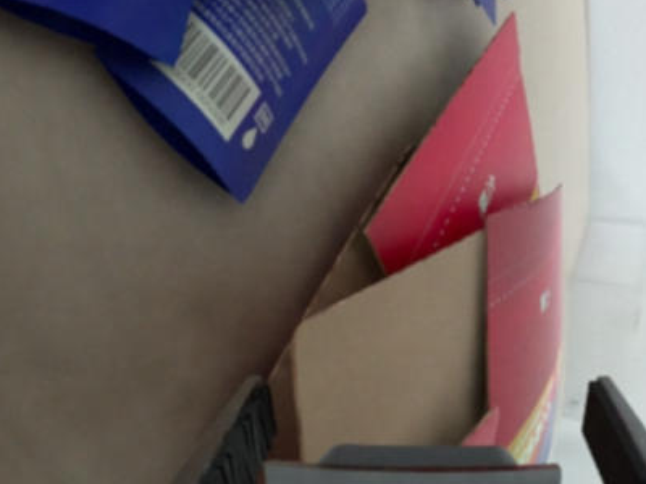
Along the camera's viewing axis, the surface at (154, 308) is 14.5 cm out.
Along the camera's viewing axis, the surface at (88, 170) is 12.3 cm out.
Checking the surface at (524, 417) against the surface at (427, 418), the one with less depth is the surface at (427, 418).
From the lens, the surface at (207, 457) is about 11.5 cm away.
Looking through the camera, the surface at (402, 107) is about 25.2 cm away.
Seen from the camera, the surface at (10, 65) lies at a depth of 10.0 cm.
